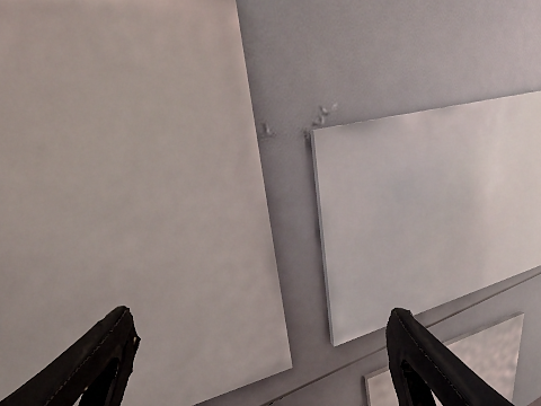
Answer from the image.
| measured fingertip distance to the offcut seen at [440, 173] | 16.4 centimetres |
| lateral move to align with the surface at [179, 281] | left: 4.3 centimetres |
| gripper tip distance to the surface at [82, 112] | 11.2 centimetres |
| forward gap from the fingertips along the tool axis to the surface at [23, 370] | 1.3 centimetres |
| depth to the surface at [179, 281] | 15.6 centimetres |
| the surface at [23, 370] lateral position vs fingertips | left: 11.1 centimetres |
